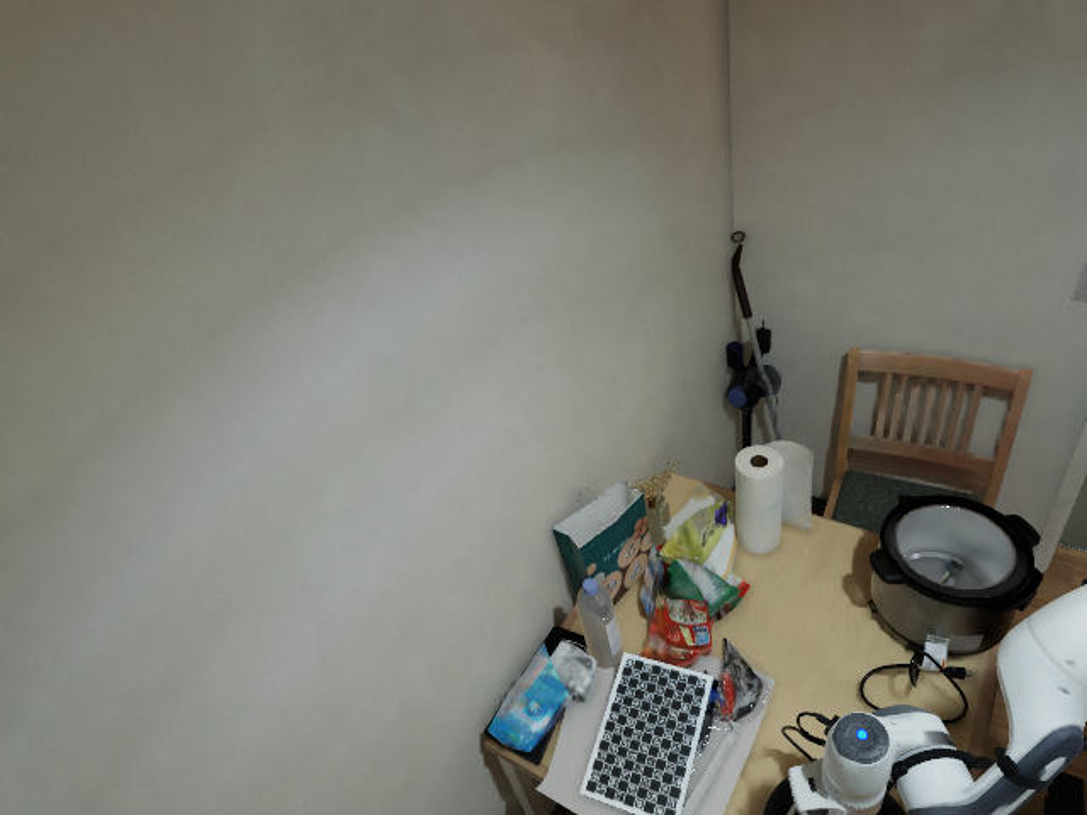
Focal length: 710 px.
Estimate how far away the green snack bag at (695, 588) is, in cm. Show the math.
True size ≈ 14.7 cm
Endpoints: (667, 570), (721, 606)
Size in pixels = sqrt((721 - 667)^2 + (606 - 570)^2) = 65 px
Distance = focal length * true size / size in pixels = 710 * 14.7 / 65 = 160.6 cm
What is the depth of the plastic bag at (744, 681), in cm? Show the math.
True size ≈ 10.4 cm
Endpoints: (720, 675), (771, 689)
Size in pixels = sqrt((771 - 720)^2 + (689 - 675)^2) = 53 px
Distance = focal length * true size / size in pixels = 710 * 10.4 / 53 = 139.3 cm
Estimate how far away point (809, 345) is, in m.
2.294
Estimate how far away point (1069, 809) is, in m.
1.815
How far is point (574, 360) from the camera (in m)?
1.553
